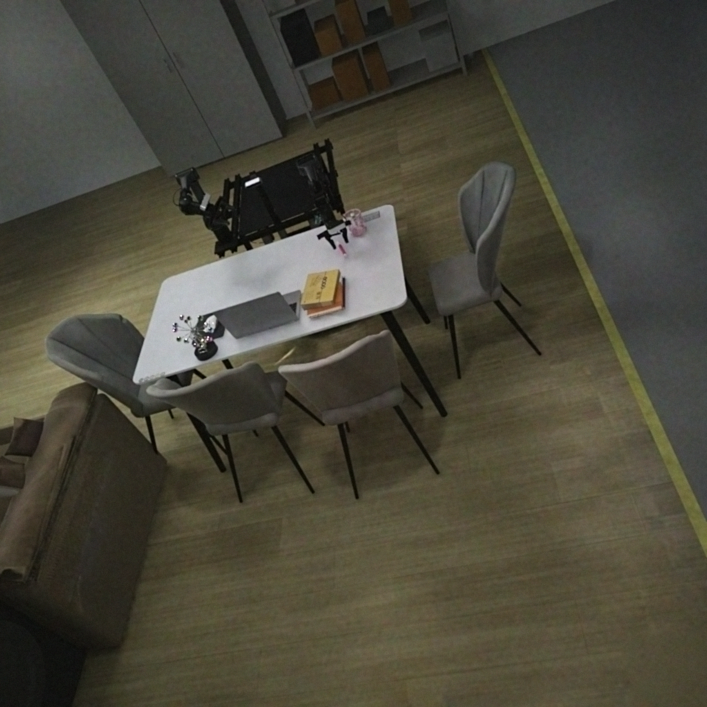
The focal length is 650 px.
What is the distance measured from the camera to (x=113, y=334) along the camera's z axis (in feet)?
10.69

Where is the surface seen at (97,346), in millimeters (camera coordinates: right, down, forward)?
(-1262, -32, 3201)

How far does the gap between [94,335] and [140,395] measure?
0.37 meters

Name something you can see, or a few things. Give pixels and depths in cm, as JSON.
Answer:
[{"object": "chair", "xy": [364, 369], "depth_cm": 238.8}, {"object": "yellow thick book", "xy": [324, 294], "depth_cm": 266.5}]

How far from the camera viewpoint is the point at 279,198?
361.1cm

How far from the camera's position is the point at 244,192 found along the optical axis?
3825 millimetres

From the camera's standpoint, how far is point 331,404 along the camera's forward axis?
2.63 metres

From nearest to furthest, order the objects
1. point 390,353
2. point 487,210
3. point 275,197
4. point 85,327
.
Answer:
point 390,353, point 487,210, point 85,327, point 275,197

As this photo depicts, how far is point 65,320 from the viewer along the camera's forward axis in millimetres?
3134

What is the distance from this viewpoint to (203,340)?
8.959 feet

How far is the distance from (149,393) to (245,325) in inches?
18.64

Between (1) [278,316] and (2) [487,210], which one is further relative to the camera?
(2) [487,210]

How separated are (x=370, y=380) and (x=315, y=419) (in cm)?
81.2

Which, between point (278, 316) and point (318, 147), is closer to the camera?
point (278, 316)

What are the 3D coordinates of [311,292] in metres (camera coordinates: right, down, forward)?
(-0.177, -0.254, 2.701)

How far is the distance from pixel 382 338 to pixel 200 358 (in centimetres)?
83.9

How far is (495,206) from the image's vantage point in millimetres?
2797

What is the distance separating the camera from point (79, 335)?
10.353 ft
